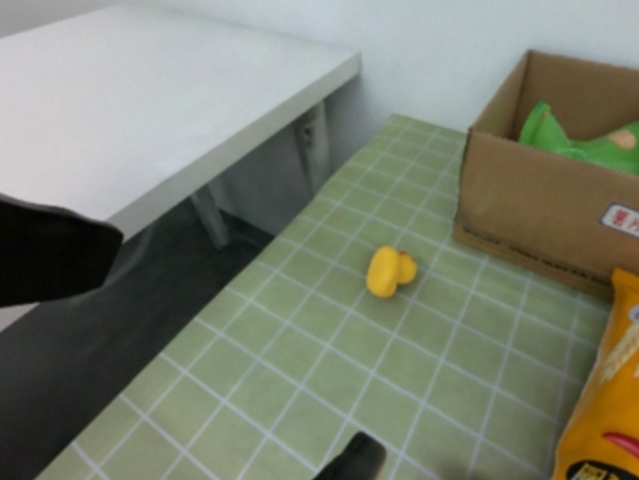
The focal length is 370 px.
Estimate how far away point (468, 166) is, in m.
0.342
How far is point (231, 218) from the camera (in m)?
1.254
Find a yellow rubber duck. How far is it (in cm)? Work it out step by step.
Location: (401, 272)
Edge pixels: (369, 265), (412, 280)
Size in the image = sqrt((412 - 369)**2 + (280 - 265)**2) = 46 px
True size ~ 4.5 cm
Distance from the camera = focal length * true size / size in the image = 370 * 4.5 / 46 = 36.2 cm
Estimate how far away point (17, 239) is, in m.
0.102
